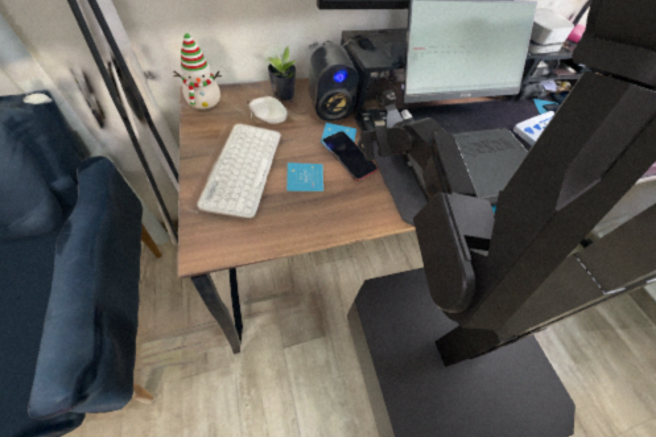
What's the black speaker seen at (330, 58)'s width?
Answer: 5.4 in
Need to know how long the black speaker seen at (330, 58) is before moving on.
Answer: 8.2 in
